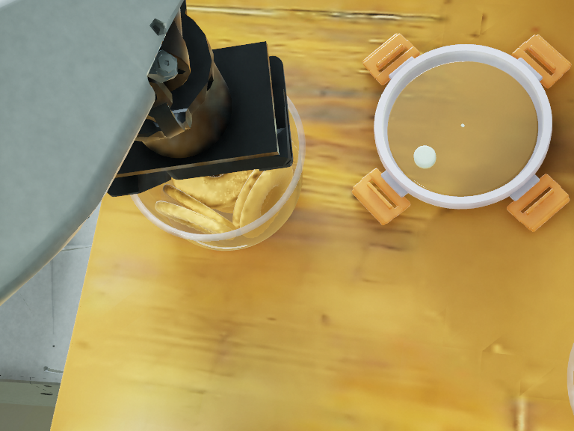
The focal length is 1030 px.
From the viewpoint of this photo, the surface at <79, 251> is 1139 millimeters away.
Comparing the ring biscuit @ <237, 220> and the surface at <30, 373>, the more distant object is the surface at <30, 373>.
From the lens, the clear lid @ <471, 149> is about 690 millimeters away.
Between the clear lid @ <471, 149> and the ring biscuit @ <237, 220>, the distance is 166 millimeters.
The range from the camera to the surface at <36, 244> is 362 millimeters.
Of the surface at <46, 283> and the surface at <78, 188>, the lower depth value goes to the surface at <78, 188>.
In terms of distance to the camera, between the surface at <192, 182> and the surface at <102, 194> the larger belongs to the surface at <192, 182>.
